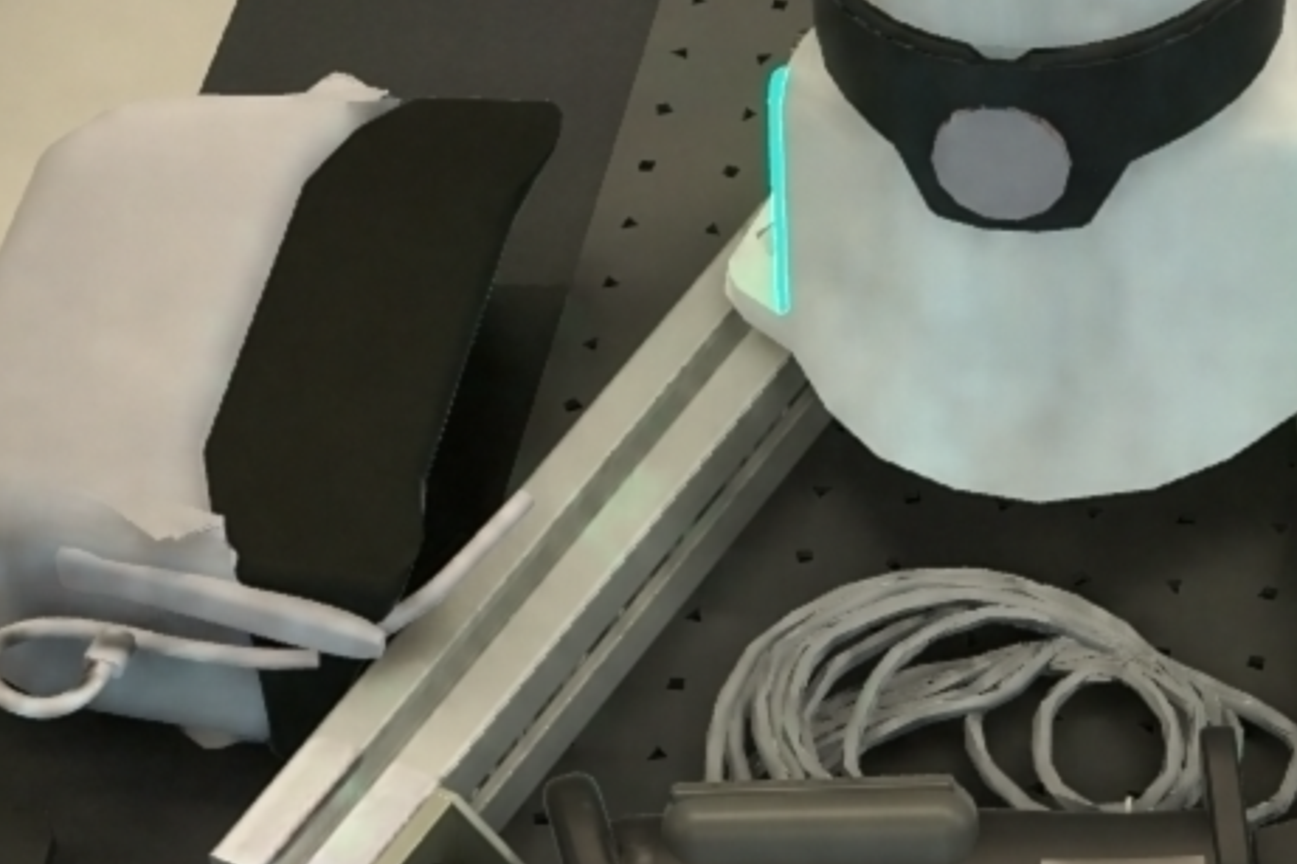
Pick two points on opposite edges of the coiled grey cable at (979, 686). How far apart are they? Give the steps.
Physical size ~ 14.2 cm
Endpoints: (737, 665), (1279, 714)
Size in pixels = sqrt((1279 - 737)**2 + (714 - 665)**2) = 544 px
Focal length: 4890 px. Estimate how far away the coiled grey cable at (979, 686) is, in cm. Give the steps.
Depth = focal length * physical size / size in pixels = 4890 * 14.2 / 544 = 127.6 cm
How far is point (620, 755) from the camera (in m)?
1.294
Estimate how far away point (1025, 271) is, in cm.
123.8
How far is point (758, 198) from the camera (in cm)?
143.2
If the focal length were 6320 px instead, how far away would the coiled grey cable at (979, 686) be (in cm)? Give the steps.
Depth = focal length * physical size / size in pixels = 6320 * 14.2 / 544 = 165.0 cm
